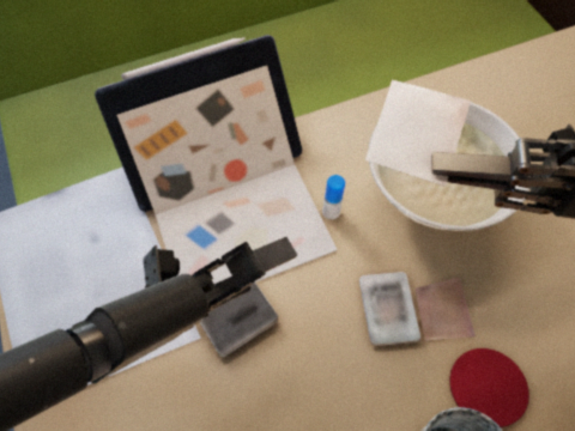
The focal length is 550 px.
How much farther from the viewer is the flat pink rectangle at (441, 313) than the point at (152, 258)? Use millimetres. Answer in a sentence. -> From the camera, the flat pink rectangle at (441, 313) is more distant than the point at (152, 258) by 241 mm.
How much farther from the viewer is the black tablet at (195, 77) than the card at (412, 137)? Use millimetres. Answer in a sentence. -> From the camera, the black tablet at (195, 77) is more distant than the card at (412, 137) by 201 mm.
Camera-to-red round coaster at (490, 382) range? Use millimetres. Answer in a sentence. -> The red round coaster at (490, 382) is at a depth of 662 mm.
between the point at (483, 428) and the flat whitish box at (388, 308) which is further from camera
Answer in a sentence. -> Of the point at (483, 428) and the flat whitish box at (388, 308), the more distant from the viewpoint is the flat whitish box at (388, 308).
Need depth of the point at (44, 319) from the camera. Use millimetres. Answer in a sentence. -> The depth of the point at (44, 319) is 690 mm.
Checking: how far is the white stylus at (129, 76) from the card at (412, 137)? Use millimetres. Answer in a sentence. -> Between the white stylus at (129, 76) and the card at (412, 137), the distance is 383 mm.
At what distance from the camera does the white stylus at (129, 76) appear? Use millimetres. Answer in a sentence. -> The depth at the white stylus at (129, 76) is 701 mm.
